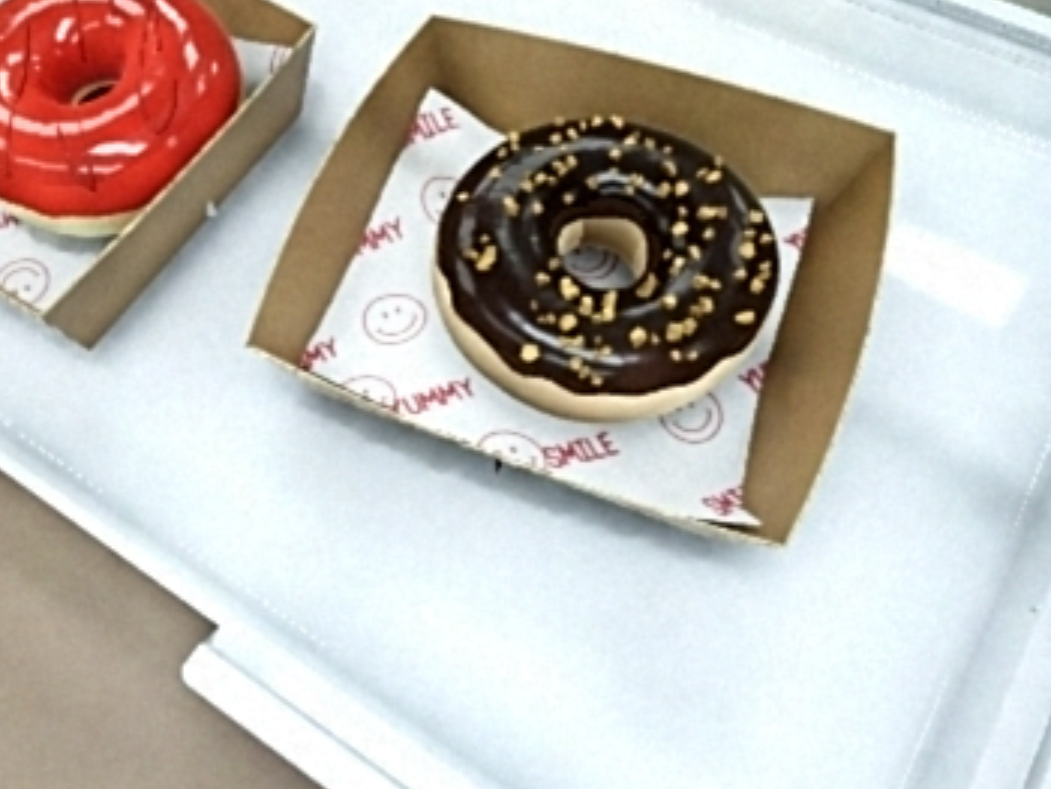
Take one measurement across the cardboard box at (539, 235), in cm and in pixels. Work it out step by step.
Physical span ≈ 15.6 cm
Edge pixels: (326, 156), (861, 356)
Span in the image = √((861 − 326)² + (356 − 156)²) = 571 px
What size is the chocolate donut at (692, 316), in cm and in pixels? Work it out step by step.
Physical span ≈ 9.1 cm
Edge pixels: (486, 151), (718, 383)
Span in the image = √((718 − 486)² + (383 − 151)²) = 328 px
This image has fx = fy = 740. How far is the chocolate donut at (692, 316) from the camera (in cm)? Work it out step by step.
Distance from the camera = focal length × physical span / span in the image = 740 × 9.1 / 328 = 20.5 cm
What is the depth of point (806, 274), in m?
0.222
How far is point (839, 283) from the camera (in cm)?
20.5
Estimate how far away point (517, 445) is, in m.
0.194
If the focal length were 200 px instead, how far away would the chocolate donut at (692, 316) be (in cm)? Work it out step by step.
Distance from the camera = focal length × physical span / span in the image = 200 × 9.1 / 328 = 5.5 cm
